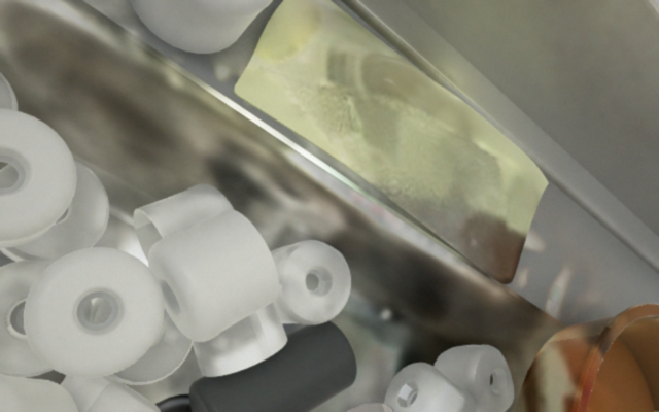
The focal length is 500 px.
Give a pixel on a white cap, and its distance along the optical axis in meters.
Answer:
(218, 263), 0.244 meters

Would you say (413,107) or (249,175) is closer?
(413,107)

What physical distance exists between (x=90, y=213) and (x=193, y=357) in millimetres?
124

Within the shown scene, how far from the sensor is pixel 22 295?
246mm

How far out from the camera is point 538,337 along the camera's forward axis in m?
0.38

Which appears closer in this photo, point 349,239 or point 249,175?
point 249,175

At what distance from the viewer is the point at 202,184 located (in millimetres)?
317

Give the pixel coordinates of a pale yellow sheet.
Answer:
(437, 176)

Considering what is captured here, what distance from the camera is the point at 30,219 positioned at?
0.21 meters

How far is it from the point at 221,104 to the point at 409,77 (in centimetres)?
9.0

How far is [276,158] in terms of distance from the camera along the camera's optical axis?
0.871ft

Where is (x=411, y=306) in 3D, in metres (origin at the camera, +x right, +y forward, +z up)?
(0.066, 0.406, -0.081)

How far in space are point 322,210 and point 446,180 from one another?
8.5 cm

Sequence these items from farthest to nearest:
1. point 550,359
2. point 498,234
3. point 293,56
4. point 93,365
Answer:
point 550,359
point 498,234
point 293,56
point 93,365

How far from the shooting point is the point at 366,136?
25.7 cm

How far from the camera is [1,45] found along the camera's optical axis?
0.821ft

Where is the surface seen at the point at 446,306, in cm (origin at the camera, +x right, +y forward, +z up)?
(8.9, 38.2, -7.7)

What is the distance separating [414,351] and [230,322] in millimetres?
229

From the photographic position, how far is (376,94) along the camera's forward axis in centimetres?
23.8
